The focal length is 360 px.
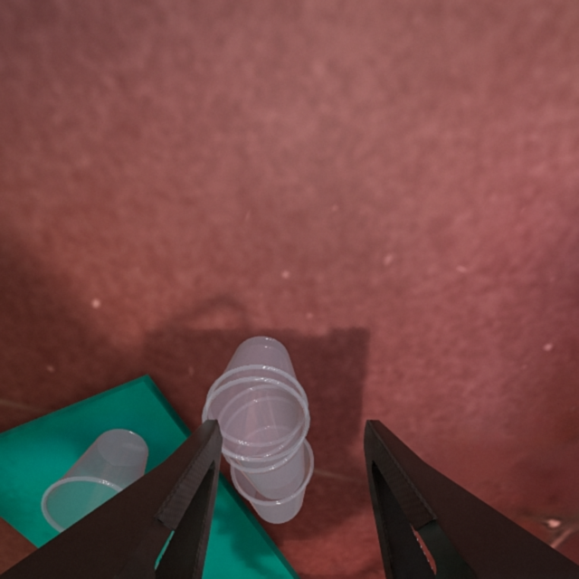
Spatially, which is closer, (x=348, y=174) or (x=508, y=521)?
(x=508, y=521)

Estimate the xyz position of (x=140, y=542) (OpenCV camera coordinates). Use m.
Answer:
(-0.029, 0.049, 0.071)

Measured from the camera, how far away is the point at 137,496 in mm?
85

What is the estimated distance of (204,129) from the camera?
14.0 cm

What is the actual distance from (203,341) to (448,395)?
130 millimetres

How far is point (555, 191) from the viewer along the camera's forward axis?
0.496 feet

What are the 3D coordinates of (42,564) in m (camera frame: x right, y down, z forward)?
(-0.044, 0.049, 0.065)

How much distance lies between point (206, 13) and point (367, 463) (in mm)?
169

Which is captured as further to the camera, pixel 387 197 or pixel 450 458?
pixel 450 458

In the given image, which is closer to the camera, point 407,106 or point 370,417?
point 407,106

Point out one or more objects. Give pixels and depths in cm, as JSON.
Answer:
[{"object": "cup", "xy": [268, 349], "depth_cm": 15.9}]

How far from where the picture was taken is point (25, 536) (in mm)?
217

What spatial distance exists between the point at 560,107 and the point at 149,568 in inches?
7.67

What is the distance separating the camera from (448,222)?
0.509 ft

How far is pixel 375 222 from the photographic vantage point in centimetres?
15.5

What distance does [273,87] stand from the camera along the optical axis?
0.442ft

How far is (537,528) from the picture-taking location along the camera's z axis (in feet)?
0.761

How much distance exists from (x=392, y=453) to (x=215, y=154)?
124mm
